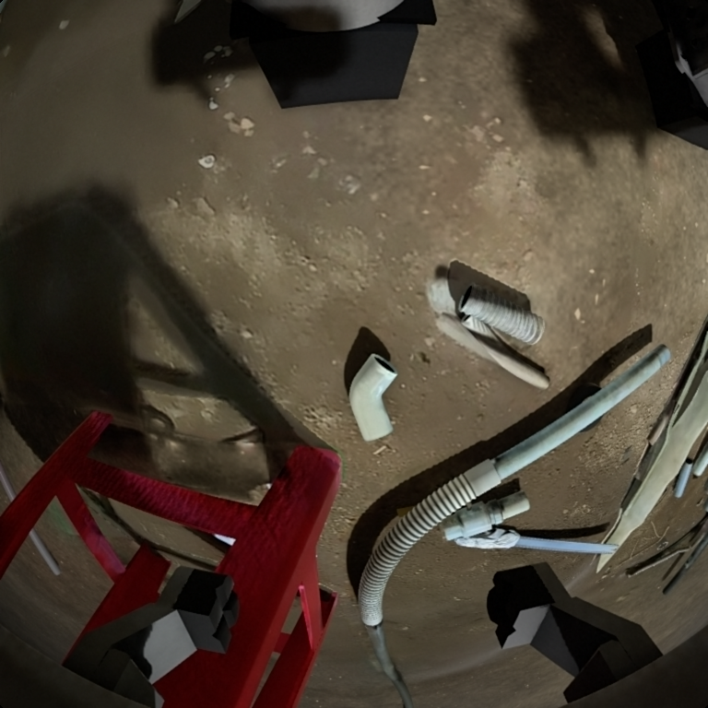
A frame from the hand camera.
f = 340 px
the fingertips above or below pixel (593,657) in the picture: above
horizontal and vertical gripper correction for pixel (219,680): left by 9.9 cm and down by 18.0 cm
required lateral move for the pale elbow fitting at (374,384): right
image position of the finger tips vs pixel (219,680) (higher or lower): higher
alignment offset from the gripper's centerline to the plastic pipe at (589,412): right by 29.8 cm and down by 5.7 cm
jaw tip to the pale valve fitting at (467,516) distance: 39.0 cm
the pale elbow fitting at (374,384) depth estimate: 35.6 cm
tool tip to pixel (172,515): 30.0 cm
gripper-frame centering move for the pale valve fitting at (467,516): right by 14.8 cm and down by 20.2 cm
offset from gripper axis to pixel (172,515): left by 18.7 cm and down by 13.3 cm
